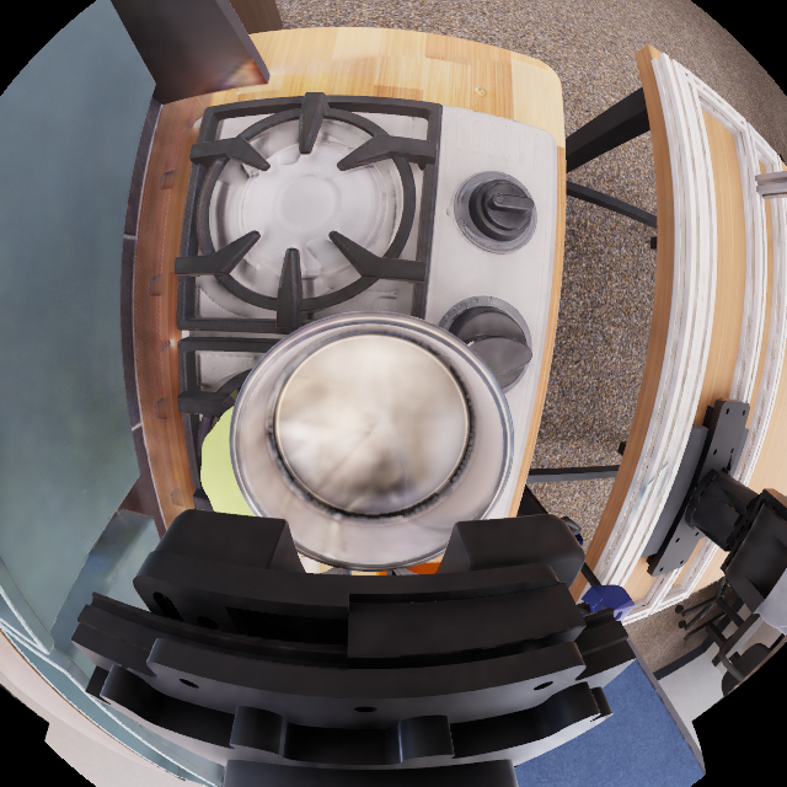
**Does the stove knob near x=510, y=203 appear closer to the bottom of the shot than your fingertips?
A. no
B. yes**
A. no

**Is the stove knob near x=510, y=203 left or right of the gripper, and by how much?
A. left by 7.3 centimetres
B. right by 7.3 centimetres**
B. right by 7.3 centimetres

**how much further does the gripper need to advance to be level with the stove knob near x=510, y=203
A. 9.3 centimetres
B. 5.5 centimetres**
B. 5.5 centimetres

